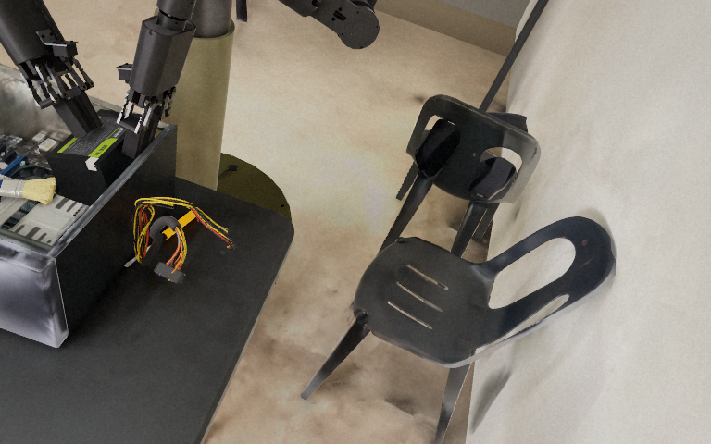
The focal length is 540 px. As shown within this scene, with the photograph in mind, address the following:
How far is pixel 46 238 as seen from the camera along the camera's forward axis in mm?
704

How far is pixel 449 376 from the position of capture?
1.420 metres

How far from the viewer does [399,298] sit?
1446 mm

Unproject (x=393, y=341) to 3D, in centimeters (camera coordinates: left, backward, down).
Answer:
(-9.3, -131.1, 28.9)

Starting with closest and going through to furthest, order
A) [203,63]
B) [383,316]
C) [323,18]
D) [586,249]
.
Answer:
[323,18], [203,63], [586,249], [383,316]

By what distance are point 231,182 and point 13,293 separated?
999 millimetres

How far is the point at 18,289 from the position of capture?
690 mm

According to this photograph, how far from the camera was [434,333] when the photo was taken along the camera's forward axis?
1403mm

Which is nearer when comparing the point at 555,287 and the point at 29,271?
the point at 29,271

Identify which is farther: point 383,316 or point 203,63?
point 383,316

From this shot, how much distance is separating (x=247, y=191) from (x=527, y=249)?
0.835 meters

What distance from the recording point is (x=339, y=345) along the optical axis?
142.4 centimetres

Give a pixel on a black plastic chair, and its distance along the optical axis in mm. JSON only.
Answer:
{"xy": [486, 183], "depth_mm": 1689}

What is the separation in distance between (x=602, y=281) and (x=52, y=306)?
3.247 feet

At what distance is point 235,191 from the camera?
165.0 centimetres

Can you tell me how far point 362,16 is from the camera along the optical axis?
839mm

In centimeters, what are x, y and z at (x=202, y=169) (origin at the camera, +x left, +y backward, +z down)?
(36.2, -128.5, -12.4)

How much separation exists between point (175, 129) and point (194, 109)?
0.859 ft
